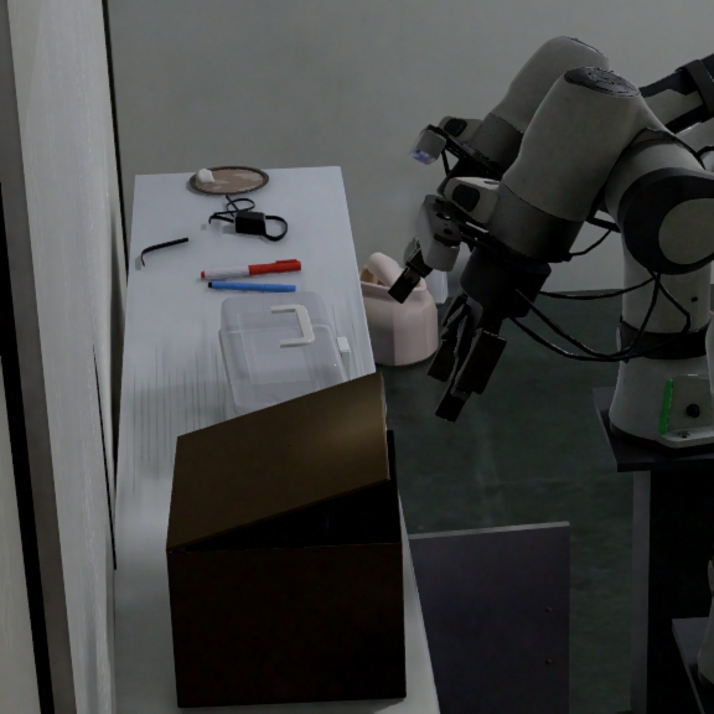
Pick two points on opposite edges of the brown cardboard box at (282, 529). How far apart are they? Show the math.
True size: about 33.6 cm
Opposite edges: (277, 404), (291, 702)
Size in the image = sqrt((291 - 277)^2 + (702 - 404)^2) = 298 px
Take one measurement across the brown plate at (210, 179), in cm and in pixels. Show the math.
True size: about 13.3 cm
Opposite edges: (188, 180), (268, 180)
Size in the image = 268 - 188 = 80 px
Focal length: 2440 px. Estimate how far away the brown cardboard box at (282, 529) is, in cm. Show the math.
Depth = focal length * true size / size in the image = 2440 * 33.6 / 298 = 275.1 cm
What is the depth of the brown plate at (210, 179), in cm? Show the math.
Depth = focal length * true size / size in the image = 2440 * 13.3 / 80 = 405.6 cm
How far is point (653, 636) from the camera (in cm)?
322.5
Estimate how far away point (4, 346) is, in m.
1.501
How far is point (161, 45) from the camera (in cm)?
449.8
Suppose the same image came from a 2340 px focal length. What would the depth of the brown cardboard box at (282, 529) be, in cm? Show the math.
Depth = focal length * true size / size in the image = 2340 * 33.6 / 298 = 263.8 cm
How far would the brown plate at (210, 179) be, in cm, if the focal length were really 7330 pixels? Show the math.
Depth = focal length * true size / size in the image = 7330 * 13.3 / 80 = 1218.6 cm
